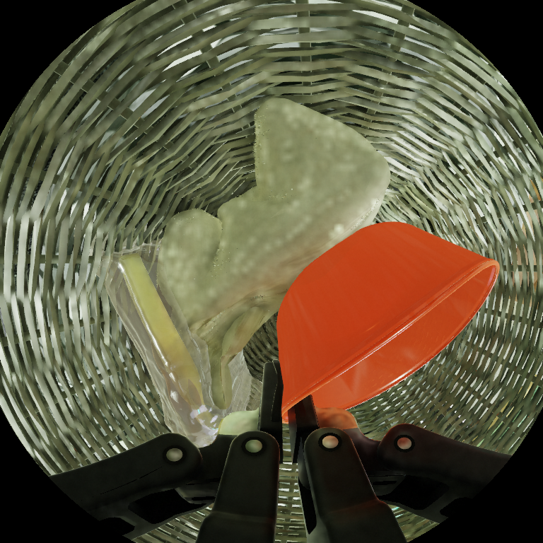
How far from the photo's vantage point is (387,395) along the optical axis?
13.3 cm

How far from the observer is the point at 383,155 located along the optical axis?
88mm

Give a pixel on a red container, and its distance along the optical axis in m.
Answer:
(400, 315), 0.038 m

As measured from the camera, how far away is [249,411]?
53mm

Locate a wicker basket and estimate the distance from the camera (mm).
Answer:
(235, 118), 62 mm

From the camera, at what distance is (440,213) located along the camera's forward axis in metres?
0.095

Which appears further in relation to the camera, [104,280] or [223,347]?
[223,347]

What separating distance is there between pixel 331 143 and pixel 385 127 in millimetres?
45

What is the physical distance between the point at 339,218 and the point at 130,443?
0.462 ft

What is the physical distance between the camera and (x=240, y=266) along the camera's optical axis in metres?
0.078

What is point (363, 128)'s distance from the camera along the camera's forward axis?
73 mm

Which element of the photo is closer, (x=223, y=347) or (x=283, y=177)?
(x=283, y=177)

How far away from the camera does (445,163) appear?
119mm

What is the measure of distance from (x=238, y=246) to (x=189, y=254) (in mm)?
26

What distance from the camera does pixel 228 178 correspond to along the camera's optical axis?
3.91 inches

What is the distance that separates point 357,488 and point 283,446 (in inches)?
5.07

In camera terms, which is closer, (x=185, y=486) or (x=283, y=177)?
(x=185, y=486)

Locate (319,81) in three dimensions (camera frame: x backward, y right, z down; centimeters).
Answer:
(-12.1, 4.0, -15.9)

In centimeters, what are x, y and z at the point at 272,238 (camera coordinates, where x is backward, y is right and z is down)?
(-7.0, 0.0, -1.1)
